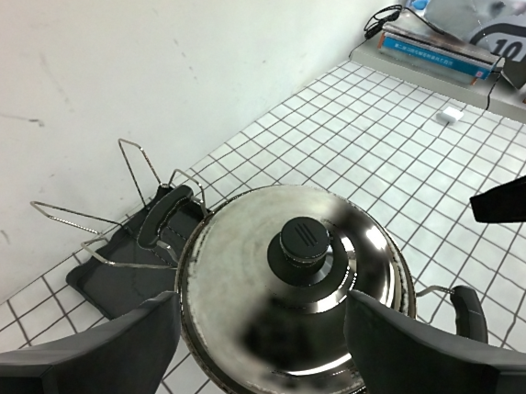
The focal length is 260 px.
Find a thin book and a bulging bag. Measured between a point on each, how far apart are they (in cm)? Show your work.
Thin book: at (450, 54), depth ~ 64.3 cm
Bulging bag: at (517, 12), depth ~ 55.6 cm
Difference across the image ~ 8.6 cm
Depth difference = 64.3 - 55.6 = 8.7 cm
Total distance = sqrt(difference across the image**2 + depth difference**2) = sqrt(8.6**2 + 8.7**2) = 12.2 cm
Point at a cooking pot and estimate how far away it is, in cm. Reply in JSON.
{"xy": [151, 225], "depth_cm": 25.2}
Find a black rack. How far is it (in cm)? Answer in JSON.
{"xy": [136, 276], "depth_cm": 38.0}
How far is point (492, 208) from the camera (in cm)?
19.7
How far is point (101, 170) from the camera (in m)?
0.368
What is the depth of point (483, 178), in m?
0.491
